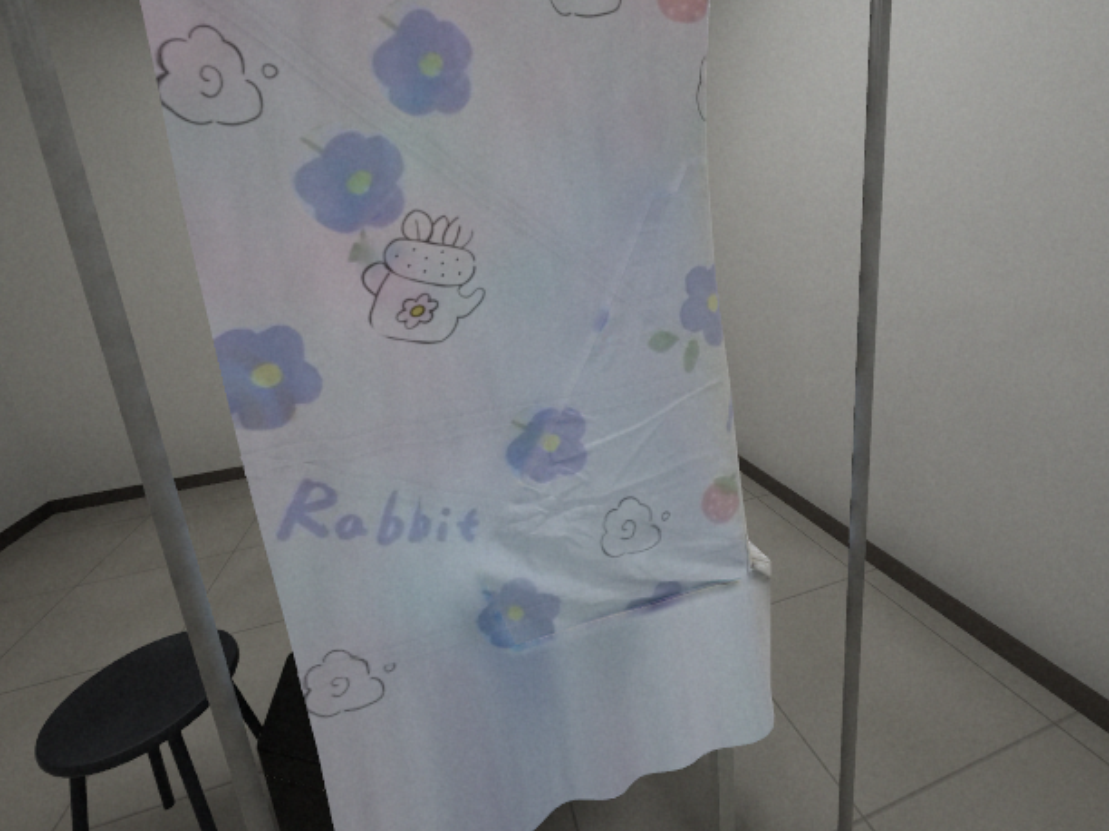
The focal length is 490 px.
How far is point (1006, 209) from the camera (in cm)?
126.1
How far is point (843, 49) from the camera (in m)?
1.657
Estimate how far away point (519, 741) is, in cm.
71.5
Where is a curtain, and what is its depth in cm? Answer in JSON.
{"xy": [531, 183], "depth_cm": 59.9}
